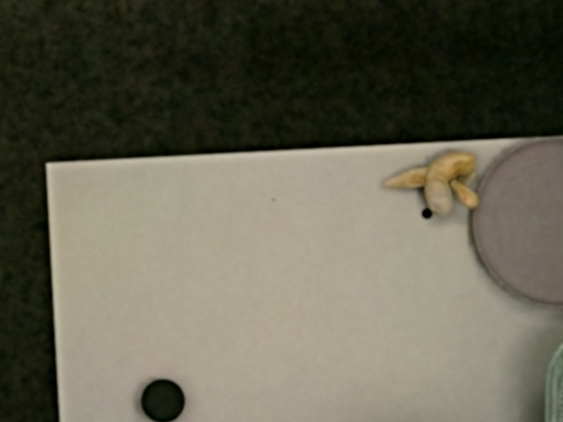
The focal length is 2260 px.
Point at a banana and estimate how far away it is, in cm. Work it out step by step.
Position in the image: (459, 168)
Endpoints: (428, 167), (439, 216)
Size in the image = sqrt((439 - 428)^2 + (216 - 167)^2) = 50 px
Actual size ≈ 7.7 cm
Depth = focal length * actual size / size in the image = 2260 * 7.7 / 50 = 348.0 cm
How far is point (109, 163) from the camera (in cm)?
349.3
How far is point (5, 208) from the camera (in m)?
4.233
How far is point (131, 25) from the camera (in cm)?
427.7
